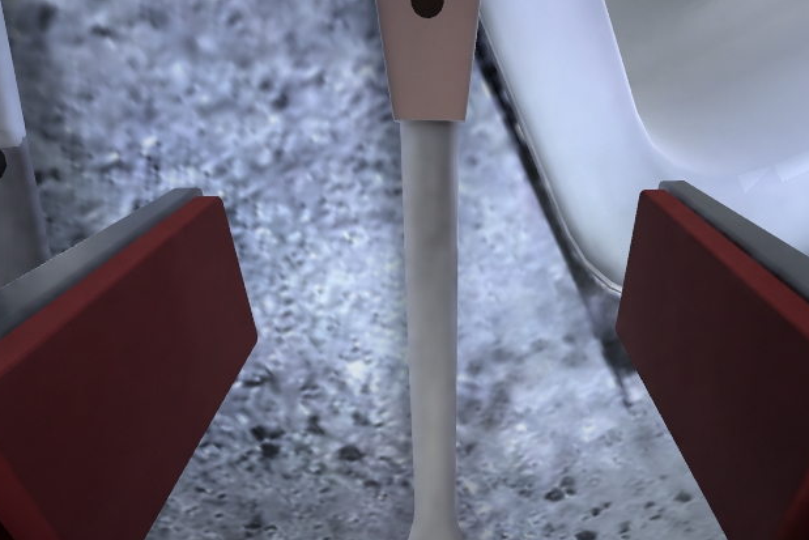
Is the gripper pointing at the point at (352, 43) tightly enough, meaning within 1.7 cm?
no
Does aligning the hand with the point at (489, 174) involve moving right?
yes
Is the gripper's aim off the point at (428, 47) by no more than 1.1 cm?
no
Approach-axis distance from fingertips to the point at (489, 174), please. Give it in cm.
7.7 cm
